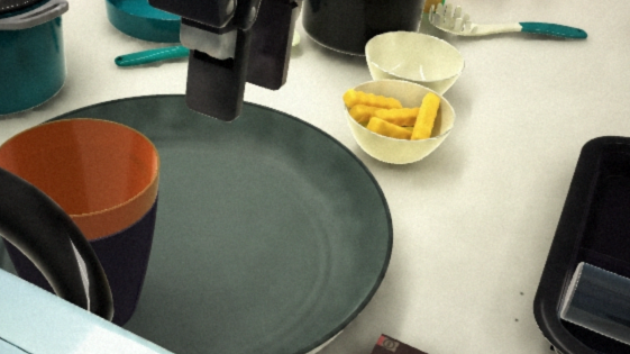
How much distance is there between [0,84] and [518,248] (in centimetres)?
37.9

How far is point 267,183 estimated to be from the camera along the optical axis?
52.3 centimetres

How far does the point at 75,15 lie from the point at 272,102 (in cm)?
22.1

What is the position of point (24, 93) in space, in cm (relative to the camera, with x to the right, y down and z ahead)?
(-21.3, -6.1, 56.0)

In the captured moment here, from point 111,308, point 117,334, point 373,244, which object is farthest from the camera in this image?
point 373,244

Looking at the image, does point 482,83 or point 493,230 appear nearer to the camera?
point 493,230

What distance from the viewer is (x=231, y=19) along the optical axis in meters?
0.263

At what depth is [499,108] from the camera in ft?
2.113

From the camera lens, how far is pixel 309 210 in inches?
19.84

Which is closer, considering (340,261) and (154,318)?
(154,318)

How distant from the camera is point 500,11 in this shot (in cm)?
79.9

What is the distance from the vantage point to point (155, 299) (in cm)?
43.0

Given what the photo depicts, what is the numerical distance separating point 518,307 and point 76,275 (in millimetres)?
329

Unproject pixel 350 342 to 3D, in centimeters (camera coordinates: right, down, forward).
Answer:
(2.0, 9.3, 42.7)

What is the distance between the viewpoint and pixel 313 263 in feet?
1.526

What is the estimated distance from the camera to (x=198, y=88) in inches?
11.26

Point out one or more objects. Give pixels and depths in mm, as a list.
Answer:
- pasta server (539, 27): 752 mm
- cream bowl (425, 56): 660 mm
- toy fry (419, 128): 543 mm
- water bottle (629, 299): 424 mm

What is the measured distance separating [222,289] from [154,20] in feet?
0.996
